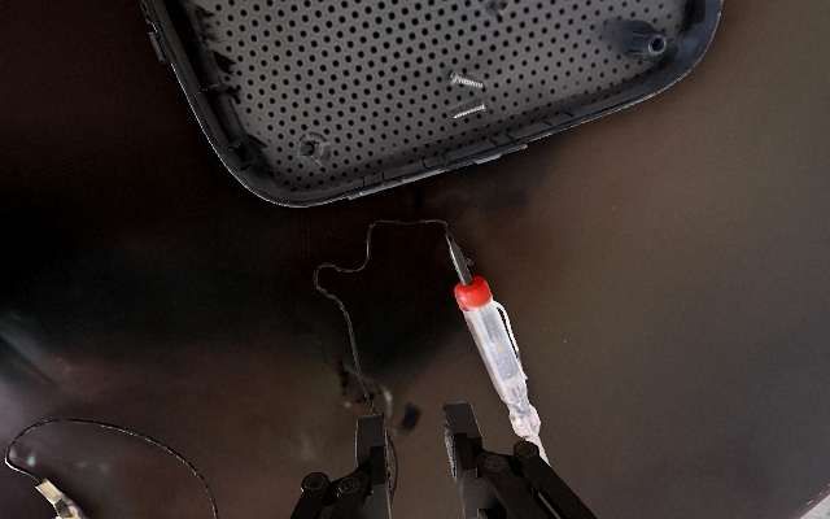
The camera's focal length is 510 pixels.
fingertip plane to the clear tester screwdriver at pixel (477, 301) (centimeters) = 3.7
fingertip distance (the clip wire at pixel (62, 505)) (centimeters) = 17.7
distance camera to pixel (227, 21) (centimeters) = 16.3
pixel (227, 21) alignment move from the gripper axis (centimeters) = left 5.5, up 12.3
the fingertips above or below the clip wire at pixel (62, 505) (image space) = above
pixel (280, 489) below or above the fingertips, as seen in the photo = below
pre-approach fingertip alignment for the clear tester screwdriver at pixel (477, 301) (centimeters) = right 2.9, up 2.4
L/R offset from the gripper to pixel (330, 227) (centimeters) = left 2.7
